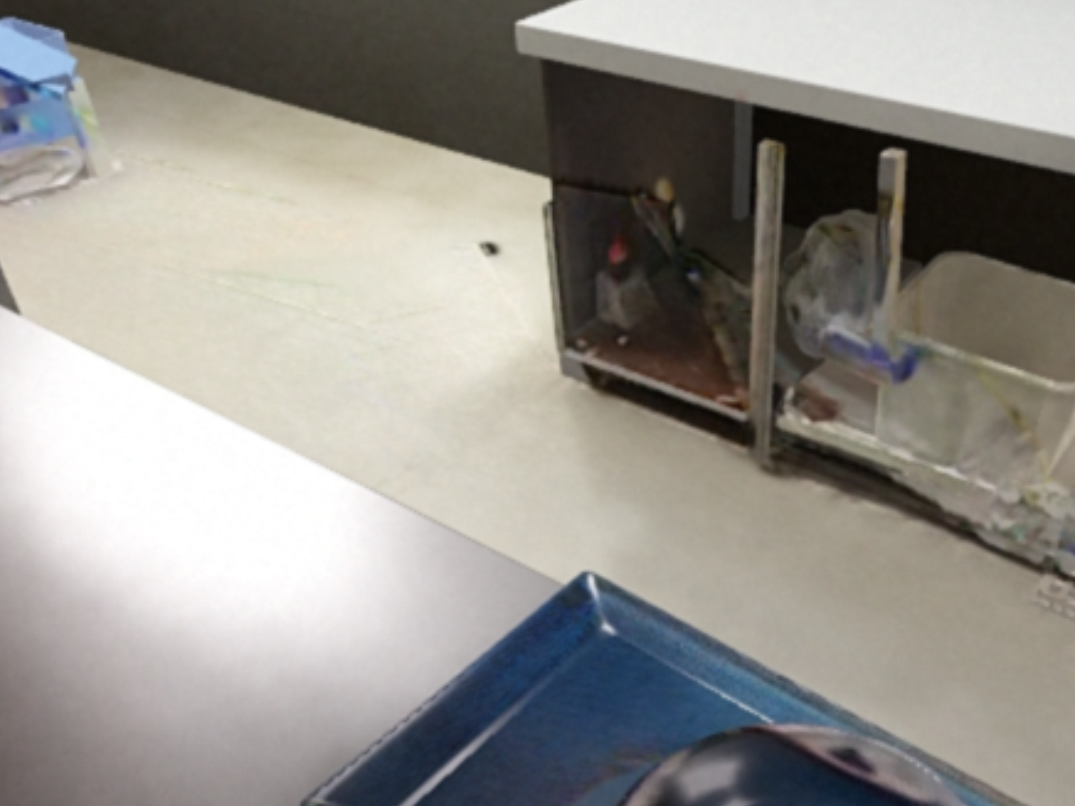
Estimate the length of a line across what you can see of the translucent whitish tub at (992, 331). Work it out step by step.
True span ≈ 33.8 cm
Edges: (960, 470), (1020, 268)
Span in pixels = √((1020 - 960)² + (470 - 268)²) = 211 px
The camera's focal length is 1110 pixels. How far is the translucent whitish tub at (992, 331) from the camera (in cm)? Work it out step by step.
Distance from the camera = focal length · true span / span in pixels = 1110 · 33.8 / 211 = 177.8 cm
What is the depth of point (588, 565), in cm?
168.7
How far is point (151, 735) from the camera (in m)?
0.57
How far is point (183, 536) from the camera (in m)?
0.69
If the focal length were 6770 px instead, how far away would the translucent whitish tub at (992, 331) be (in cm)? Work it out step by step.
Distance from the camera = focal length · true span / span in pixels = 6770 · 33.8 / 211 = 1084.5 cm
